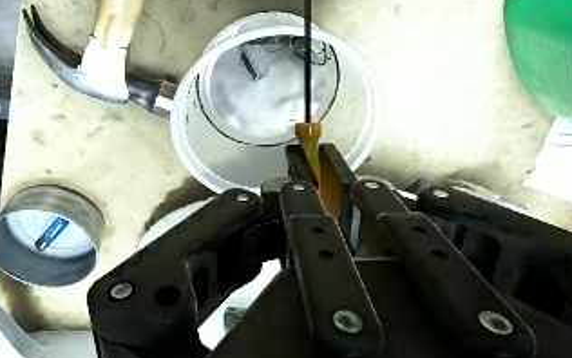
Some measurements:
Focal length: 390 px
**Question:** Distance of the small screwdriver located at (306, 136) from the lens? Use centimetres. Tell me briefly.
**Answer:** Depth: 16.2 cm.

**Question:** Give the depth of pixel (543, 103) relative to the camera. Use centimetres. Tell me briefly.
**Answer:** I'd say 29.8 cm.

**Question:** Pixel (471, 329) and the small metal dish located at (13, 226): which one is nearer to the camera? Tell me briefly.
**Answer:** Pixel (471, 329) is nearer.

